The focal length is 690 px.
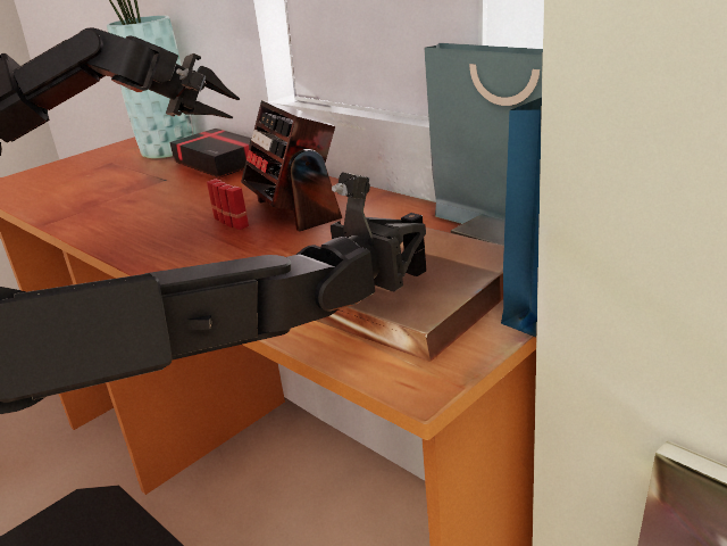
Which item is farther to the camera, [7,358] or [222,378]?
[222,378]

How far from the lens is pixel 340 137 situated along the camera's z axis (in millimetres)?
1411

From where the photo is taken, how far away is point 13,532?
1.32m

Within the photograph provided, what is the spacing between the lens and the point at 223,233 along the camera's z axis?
1.26 metres

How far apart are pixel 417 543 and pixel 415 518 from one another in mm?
71

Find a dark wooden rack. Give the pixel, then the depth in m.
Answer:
[311,135], 1.191 m

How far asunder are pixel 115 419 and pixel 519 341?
1.51 metres

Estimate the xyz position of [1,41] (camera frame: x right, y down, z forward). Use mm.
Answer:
(-1213, -775, 2325)

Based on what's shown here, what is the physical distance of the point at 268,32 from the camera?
4.888 ft

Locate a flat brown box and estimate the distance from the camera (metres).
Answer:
[361,325], 0.895 metres

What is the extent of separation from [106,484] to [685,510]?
147.4cm

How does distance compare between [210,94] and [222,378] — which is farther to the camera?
[222,378]

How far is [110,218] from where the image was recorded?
138.0 cm

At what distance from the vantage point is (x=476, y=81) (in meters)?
1.06

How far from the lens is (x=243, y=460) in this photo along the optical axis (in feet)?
5.94

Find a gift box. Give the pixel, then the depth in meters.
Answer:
(215, 158), 1.514 meters

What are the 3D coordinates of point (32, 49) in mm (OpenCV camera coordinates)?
(-1128, -761, 2364)

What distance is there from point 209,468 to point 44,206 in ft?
2.53

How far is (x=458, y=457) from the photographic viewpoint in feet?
2.76

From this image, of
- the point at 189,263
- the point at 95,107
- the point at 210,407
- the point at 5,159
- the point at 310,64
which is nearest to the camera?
the point at 189,263
